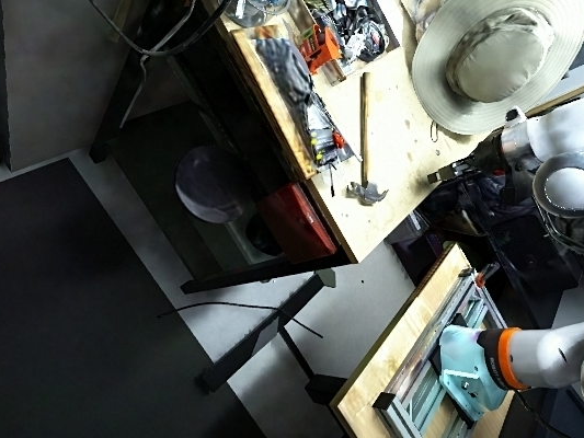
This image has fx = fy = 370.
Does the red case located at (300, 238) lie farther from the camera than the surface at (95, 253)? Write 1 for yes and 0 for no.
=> 0
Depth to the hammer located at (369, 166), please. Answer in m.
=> 0.720
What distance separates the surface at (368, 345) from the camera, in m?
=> 1.840
